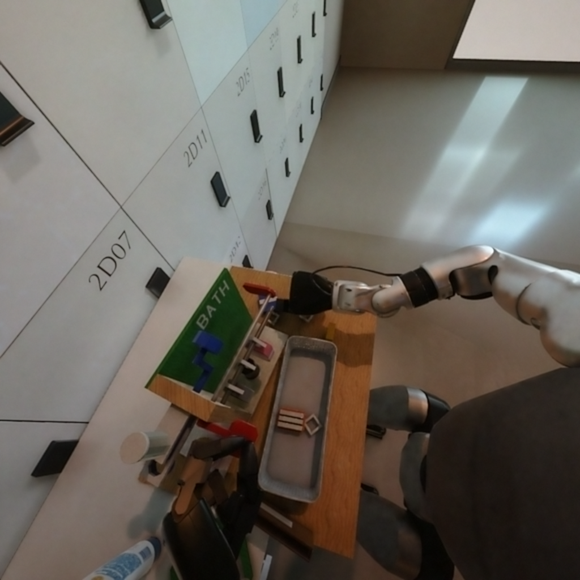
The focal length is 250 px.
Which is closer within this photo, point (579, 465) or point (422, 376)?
point (579, 465)

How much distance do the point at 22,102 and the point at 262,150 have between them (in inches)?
36.48

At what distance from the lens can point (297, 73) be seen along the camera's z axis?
1409 mm

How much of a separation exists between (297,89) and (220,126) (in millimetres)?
1028

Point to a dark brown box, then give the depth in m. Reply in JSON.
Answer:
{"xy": [287, 529], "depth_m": 0.350}

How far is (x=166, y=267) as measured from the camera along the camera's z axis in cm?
64.9

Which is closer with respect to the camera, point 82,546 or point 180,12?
point 82,546

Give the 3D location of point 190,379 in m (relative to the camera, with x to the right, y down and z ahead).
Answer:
(-0.156, 0.140, 0.388)

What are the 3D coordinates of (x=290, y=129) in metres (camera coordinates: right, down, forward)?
(0.005, -0.971, 1.496)

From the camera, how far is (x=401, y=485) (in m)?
0.462

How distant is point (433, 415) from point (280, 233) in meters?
1.415

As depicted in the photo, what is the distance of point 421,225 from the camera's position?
5.497ft

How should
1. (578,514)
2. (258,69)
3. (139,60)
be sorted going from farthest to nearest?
(258,69)
(139,60)
(578,514)

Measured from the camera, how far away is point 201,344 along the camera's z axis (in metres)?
0.288

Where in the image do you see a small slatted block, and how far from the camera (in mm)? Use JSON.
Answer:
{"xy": [290, 419], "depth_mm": 449}

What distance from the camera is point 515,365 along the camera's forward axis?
1.210 meters

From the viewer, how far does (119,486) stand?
17.45 inches

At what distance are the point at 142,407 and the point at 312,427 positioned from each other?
348 millimetres

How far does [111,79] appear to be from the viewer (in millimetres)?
421
